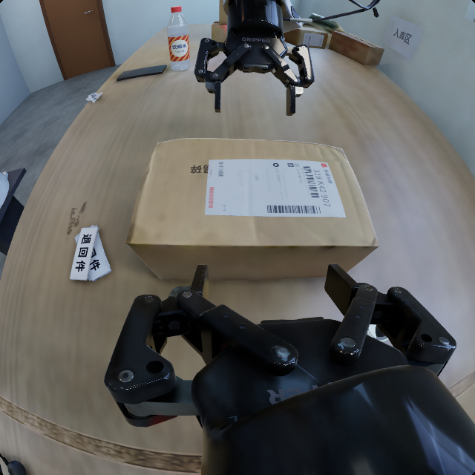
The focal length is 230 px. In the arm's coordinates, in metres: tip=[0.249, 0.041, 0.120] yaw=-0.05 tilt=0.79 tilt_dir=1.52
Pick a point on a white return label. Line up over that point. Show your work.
White return label: at (87, 243)
Where the gripper would land: (252, 301)
Gap right in the image ≈ -0.231 m
Gap up in the image ≈ 0.069 m
Image right, in the arm's axes = (cos(yaw), sin(yaw)) = (cos(-0.05), sin(-0.05)) = (0.999, -0.050)
Image up, in the arm's axes = (-sin(yaw), cos(yaw)) = (0.050, 0.999)
Move = gap right * image right + gap up * image up = -0.231 * (0.999, -0.050) + 0.069 * (0.050, 0.999) = (-0.227, 0.080) m
New position = tip + move = (0.249, 0.041) + (-0.227, 0.080) = (0.022, 0.121) m
Distance to move = sqrt((-0.227)^2 + 0.080^2) = 0.241 m
Lined up to begin with (within 0.02 m)? 0.241 >= 0.02, so no
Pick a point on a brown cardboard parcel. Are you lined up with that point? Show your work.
Brown cardboard parcel: at (265, 227)
Where the gripper would land: (252, 301)
Gap right in the image ≈ 0.002 m
Gap up in the image ≈ 0.041 m
Image right, in the arm's axes = (cos(yaw), sin(yaw)) = (cos(-0.05), sin(-0.05)) = (0.999, -0.050)
Image up, in the arm's axes = (-sin(yaw), cos(yaw)) = (0.050, 0.999)
Move = gap right * image right + gap up * image up = 0.002 * (0.999, -0.050) + 0.041 * (0.050, 0.999) = (0.004, 0.041) m
New position = tip + move = (0.249, 0.041) + (0.004, 0.041) = (0.253, 0.082) m
Distance to move = sqrt(0.004^2 + 0.041^2) = 0.041 m
Lined up (within 0.02 m)? 0.041 >= 0.02, so no
